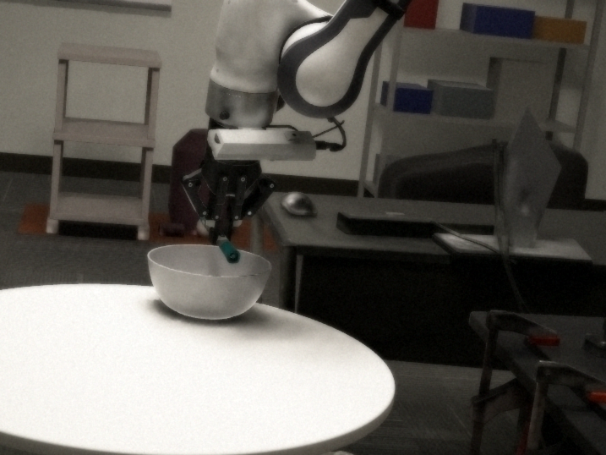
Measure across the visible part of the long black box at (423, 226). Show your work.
True span ≈ 34.9 cm
Edges: (336, 222), (493, 230)
Span in the image = √((493 - 336)² + (230 - 222)²) = 157 px
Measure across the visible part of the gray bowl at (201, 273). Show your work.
True span ≈ 15.3 cm
Edges: (150, 277), (264, 286)
Span in the image = √((264 - 150)² + (286 - 277)²) = 114 px
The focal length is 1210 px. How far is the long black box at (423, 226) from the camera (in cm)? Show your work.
Depth = focal length · true span / span in the image = 1210 · 34.9 / 157 = 269.0 cm
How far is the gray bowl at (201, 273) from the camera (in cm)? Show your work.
Depth = focal length · true span / span in the image = 1210 · 15.3 / 114 = 162.4 cm
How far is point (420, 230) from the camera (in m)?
2.61
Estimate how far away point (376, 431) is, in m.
3.29
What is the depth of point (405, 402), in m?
3.54
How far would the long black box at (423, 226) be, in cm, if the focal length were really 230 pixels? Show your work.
Depth = focal length · true span / span in the image = 230 · 34.9 / 157 = 51.1 cm
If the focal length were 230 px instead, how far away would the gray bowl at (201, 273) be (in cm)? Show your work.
Depth = focal length · true span / span in the image = 230 · 15.3 / 114 = 30.9 cm
